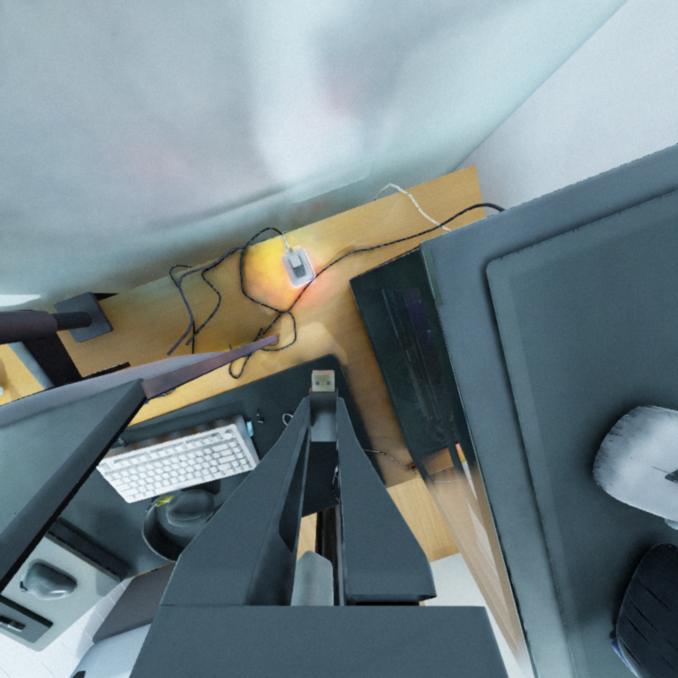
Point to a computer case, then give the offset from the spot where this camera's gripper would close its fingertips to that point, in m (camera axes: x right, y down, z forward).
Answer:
(493, 236), offset (0.086, -0.088, -0.015)

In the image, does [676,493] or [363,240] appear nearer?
[676,493]

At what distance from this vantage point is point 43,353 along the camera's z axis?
254mm

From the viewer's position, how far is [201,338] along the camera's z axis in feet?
1.564

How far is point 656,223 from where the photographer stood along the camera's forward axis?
0.111m

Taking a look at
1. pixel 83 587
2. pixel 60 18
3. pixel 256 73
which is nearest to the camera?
pixel 60 18

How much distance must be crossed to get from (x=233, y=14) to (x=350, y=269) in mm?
333

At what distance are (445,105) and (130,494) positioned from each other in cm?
99.3

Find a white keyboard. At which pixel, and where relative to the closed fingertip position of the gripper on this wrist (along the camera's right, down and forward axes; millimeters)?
[186,463], offset (-333, 242, 366)

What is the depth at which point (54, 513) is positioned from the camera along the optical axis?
8.5 cm

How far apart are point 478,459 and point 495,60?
498 millimetres

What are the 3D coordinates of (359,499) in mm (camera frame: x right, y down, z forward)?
(6, 48, 65)

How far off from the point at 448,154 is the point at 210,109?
0.544 m

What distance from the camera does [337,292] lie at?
1.555 ft

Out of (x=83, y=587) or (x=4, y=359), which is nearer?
(x=4, y=359)

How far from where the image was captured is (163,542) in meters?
0.552

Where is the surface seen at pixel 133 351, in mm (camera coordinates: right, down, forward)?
(-445, 28, 474)

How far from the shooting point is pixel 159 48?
0.554 feet

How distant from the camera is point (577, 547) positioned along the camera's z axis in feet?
0.497
